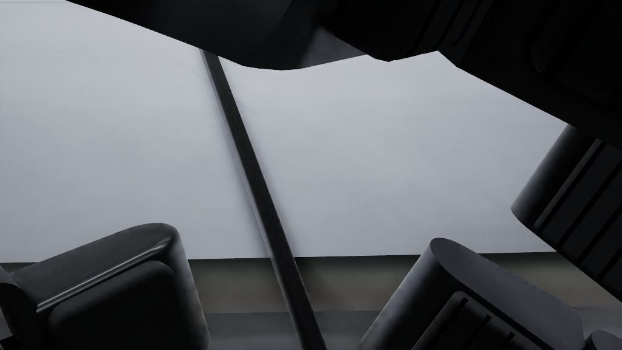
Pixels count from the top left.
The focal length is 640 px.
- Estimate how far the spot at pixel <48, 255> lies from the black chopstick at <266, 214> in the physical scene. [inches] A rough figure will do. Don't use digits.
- two inches
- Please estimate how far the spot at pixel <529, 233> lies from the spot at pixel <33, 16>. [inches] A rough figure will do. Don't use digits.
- eleven inches
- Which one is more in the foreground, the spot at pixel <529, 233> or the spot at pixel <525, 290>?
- the spot at pixel <525, 290>
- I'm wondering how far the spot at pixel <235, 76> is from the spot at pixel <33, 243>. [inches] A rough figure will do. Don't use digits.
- five inches
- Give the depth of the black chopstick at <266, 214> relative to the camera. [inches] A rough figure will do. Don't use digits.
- six inches
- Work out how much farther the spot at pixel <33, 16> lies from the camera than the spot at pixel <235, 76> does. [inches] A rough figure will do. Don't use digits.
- three inches
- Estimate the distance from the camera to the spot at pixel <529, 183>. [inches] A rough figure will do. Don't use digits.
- four inches
